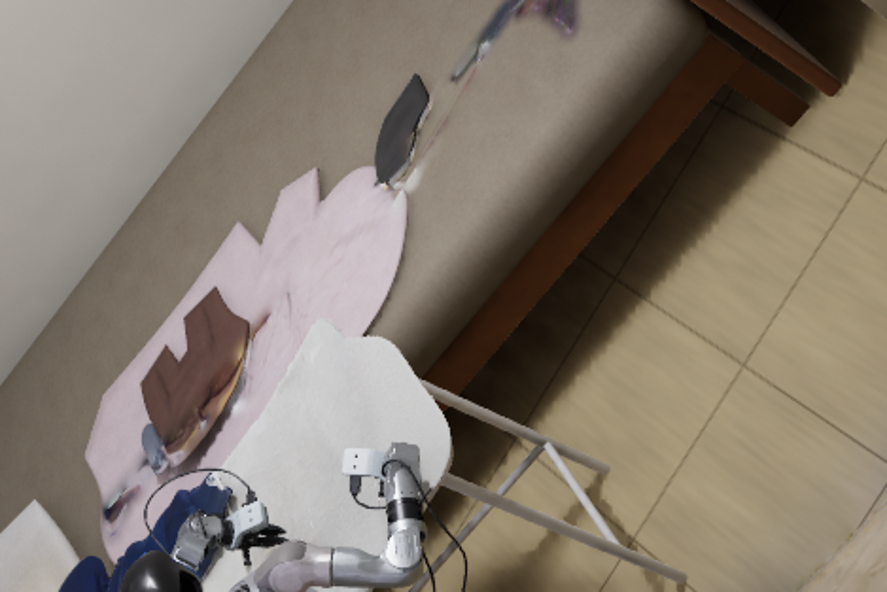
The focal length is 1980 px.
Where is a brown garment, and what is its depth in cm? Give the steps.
Position in the image: (210, 381)
Edges: (157, 433), (236, 315)
Size in the image = √((236 − 157)² + (433 − 315)²) = 142 px
Real size ≈ 32.5 cm
Depth = focal length × real size / size in the image = 1980 × 32.5 / 142 = 453.2 cm
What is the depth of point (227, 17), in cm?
490.2
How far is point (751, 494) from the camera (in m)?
3.968
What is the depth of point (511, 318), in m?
4.262
